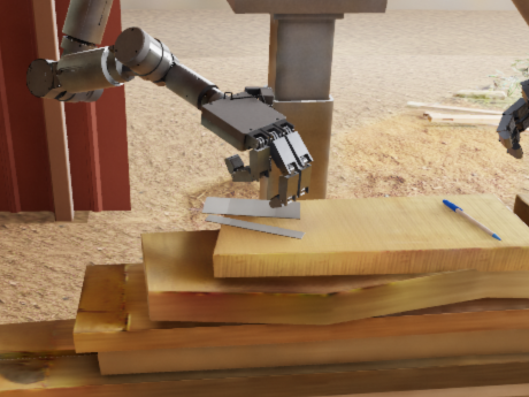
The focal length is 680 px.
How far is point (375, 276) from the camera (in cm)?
105.0
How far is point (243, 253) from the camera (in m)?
1.008
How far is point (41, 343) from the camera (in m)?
1.105
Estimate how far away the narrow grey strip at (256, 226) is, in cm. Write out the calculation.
Actual size ≈ 16.3 cm
Opposite edges: (205, 217), (302, 235)
Size in the image = √((302 - 205)² + (235 - 217)²) = 99 px
Depth = focal length × actual size / size in the image = 680 × 16.3 / 99 = 112.0 cm
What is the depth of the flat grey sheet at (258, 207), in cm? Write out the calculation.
Actual size ≈ 16.3 cm
Opposite edges: (203, 205), (299, 210)
Size in the image = √((299 - 203)² + (210 - 205)²) = 96 px
Depth = focal length × actual size / size in the image = 680 × 16.3 / 96 = 115.5 cm
